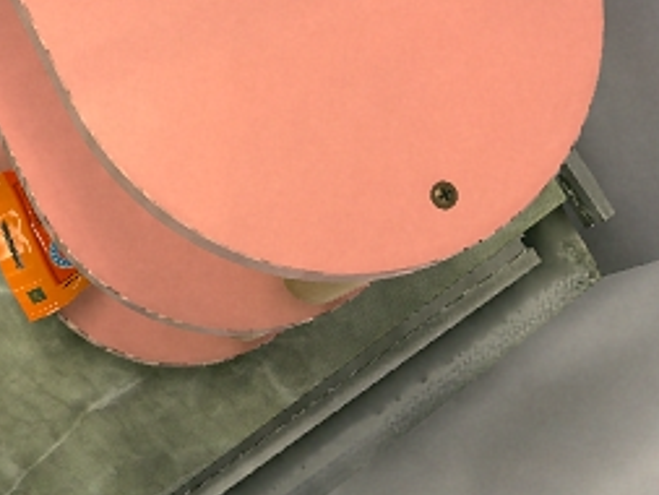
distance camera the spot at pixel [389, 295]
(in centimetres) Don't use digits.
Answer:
Eighty centimetres
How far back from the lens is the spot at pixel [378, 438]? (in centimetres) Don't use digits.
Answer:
Eighty-six centimetres
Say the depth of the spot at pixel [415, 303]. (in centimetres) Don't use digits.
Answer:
Eighty-one centimetres
